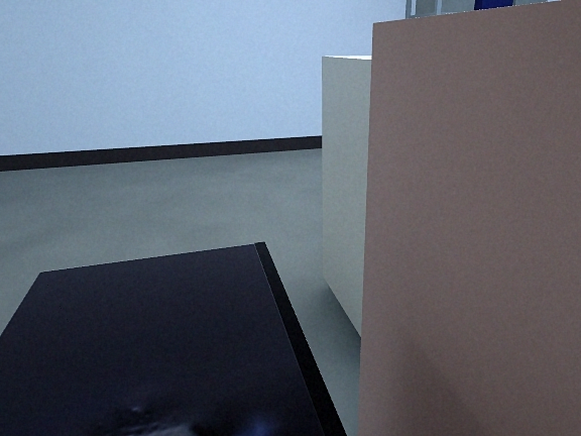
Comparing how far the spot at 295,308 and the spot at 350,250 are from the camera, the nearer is the spot at 350,250.
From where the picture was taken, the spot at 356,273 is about 105cm away.
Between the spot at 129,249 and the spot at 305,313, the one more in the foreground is the spot at 305,313.
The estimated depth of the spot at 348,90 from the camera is 96cm.
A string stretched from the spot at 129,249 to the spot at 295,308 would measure 78cm.
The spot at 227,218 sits 196cm from the camera.
